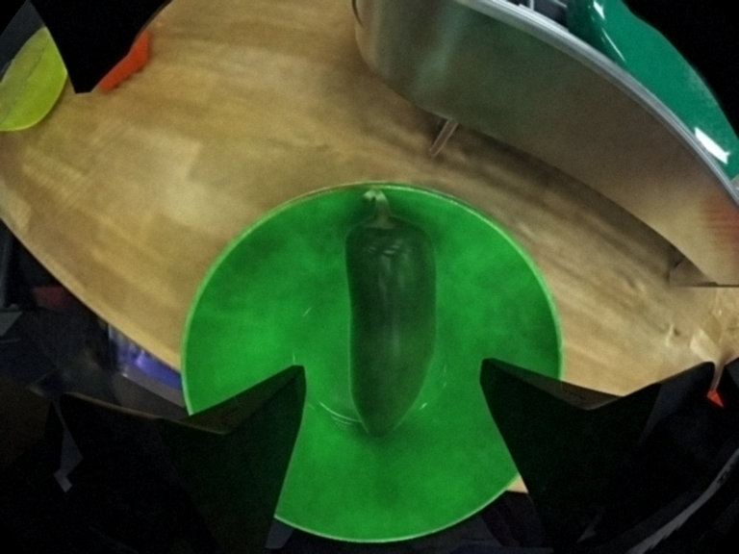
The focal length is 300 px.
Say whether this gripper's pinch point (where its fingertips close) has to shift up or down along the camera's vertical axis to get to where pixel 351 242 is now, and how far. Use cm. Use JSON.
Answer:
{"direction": "up", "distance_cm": 4.9}

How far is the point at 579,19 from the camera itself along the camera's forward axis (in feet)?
0.35

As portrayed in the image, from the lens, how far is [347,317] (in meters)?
0.17

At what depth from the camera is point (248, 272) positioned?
0.381 feet

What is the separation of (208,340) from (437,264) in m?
0.11

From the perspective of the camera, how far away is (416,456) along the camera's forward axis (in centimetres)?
14.7

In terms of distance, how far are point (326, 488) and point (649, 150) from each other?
207 mm

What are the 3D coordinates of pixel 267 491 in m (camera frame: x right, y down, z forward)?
(-0.026, 0.056, 0.062)

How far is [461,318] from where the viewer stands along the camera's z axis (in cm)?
15.7

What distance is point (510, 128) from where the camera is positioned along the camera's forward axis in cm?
10.4

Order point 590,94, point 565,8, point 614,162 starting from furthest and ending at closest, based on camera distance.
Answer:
point 565,8 → point 614,162 → point 590,94

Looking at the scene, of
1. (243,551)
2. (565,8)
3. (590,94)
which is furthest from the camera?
(565,8)

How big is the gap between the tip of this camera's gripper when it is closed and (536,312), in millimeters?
63

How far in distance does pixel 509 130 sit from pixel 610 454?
0.382 ft

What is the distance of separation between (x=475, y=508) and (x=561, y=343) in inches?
3.38

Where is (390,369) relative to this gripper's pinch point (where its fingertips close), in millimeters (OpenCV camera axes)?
(-1, 1, 13)

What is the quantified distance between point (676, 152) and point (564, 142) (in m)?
0.05

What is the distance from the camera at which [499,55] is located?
68 millimetres

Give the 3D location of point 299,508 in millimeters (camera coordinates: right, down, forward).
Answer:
(-33, 110, 113)

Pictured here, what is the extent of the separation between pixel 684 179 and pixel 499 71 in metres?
0.09

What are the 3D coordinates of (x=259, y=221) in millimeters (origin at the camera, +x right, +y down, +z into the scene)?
(-39, -20, 101)

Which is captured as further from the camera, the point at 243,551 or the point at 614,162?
the point at 614,162

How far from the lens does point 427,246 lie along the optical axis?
10.6 cm

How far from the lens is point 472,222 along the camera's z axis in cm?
10.7

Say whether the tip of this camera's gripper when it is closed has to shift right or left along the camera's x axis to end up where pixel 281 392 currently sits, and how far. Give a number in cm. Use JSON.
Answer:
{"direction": "left", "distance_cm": 3.4}

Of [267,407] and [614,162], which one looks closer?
[267,407]

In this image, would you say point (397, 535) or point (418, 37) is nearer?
point (418, 37)
